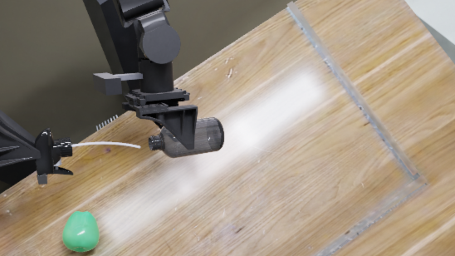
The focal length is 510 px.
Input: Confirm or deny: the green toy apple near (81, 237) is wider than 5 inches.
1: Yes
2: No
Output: 2
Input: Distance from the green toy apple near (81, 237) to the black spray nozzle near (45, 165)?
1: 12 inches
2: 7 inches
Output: 2
